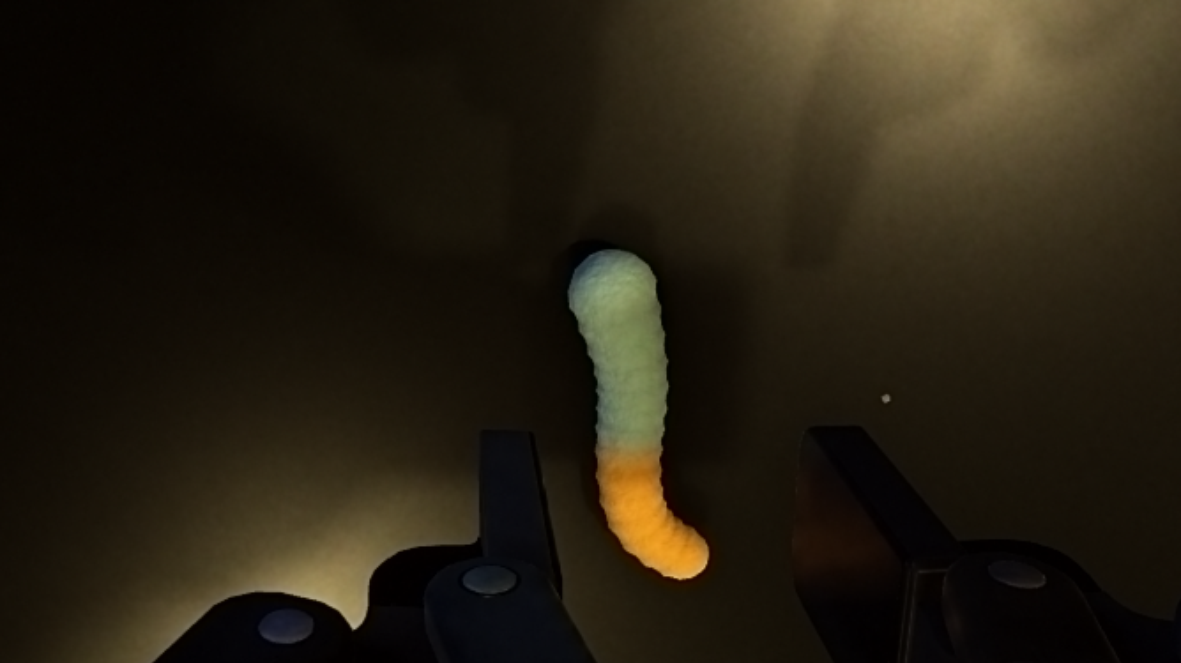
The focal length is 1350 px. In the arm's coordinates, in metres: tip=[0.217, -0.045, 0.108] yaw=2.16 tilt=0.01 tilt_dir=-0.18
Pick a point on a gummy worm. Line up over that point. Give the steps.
Gummy worm: at (635, 389)
Going straight down, the gripper lands at: (629, 404)
Gap right in the picture ~ 0.001 m
Gap up in the picture ~ 0.003 m
Picture right, in the arm's axes = (cos(yaw), sin(yaw)) = (cos(2.16), sin(2.16)) = (-0.556, 0.831)
Picture up, in the arm's axes = (-sin(yaw), cos(yaw)) = (-0.831, -0.556)
Move = gap right * picture right + gap up * picture up = 0.001 * (-0.556, 0.831) + 0.003 * (-0.831, -0.556) = (-0.003, -0.001) m
Goal = tip + move = (0.217, -0.045) + (-0.003, -0.001) = (0.214, -0.046) m
Length of the move = sqrt((-0.003)**2 + (-0.001)**2) = 0.003 m
Lined up before the move (within 0.02 m)? 0.003 < 0.02, so yes
